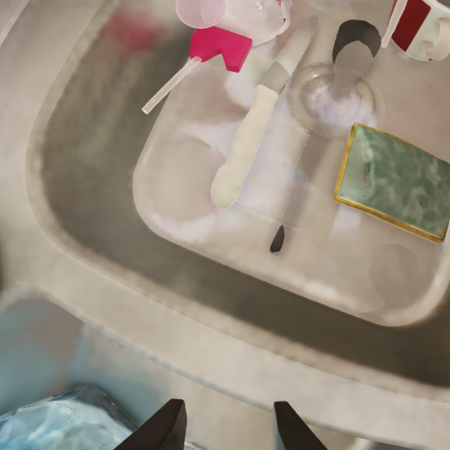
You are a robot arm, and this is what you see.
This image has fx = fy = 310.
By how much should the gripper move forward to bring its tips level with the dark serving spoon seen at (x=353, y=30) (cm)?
22.0 cm.
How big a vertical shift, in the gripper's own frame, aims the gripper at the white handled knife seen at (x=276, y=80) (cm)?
16.0 cm up.
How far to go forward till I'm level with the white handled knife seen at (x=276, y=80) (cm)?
21.5 cm.
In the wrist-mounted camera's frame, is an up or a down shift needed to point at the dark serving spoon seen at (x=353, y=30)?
Up.
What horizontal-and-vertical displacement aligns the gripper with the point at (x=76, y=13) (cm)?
11.6 cm to the left, 19.2 cm up.
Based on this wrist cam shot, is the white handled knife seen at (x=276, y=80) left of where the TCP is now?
No.
